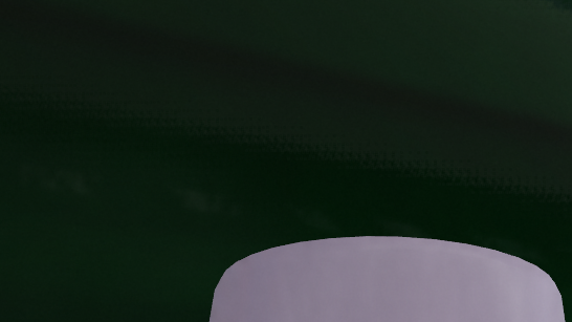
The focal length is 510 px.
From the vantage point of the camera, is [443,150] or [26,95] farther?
[443,150]

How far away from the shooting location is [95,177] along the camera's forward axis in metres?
0.288

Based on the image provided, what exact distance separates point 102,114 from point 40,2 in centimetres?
8.7

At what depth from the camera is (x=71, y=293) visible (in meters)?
0.256

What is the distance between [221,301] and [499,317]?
4.3 cm

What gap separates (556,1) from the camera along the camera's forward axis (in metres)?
0.451

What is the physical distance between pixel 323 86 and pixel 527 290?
0.289 m

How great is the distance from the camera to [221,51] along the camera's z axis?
34.7cm

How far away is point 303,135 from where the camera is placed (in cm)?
32.5

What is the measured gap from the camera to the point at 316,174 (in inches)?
12.31

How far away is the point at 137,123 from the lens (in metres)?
0.310

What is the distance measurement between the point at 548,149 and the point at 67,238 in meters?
0.321

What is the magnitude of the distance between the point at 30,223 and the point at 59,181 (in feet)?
0.084

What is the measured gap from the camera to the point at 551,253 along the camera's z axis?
0.313 m

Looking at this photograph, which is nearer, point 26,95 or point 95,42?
point 26,95

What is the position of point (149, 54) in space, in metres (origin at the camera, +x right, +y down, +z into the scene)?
(-0.081, -0.064, 0.336)

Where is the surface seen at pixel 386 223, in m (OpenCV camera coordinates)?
(0.062, 0.039, 0.303)

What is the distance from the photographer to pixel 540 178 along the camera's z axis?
0.343 meters

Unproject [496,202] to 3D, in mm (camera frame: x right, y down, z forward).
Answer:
(143, 28, 326)

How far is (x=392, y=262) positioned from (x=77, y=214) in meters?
0.242
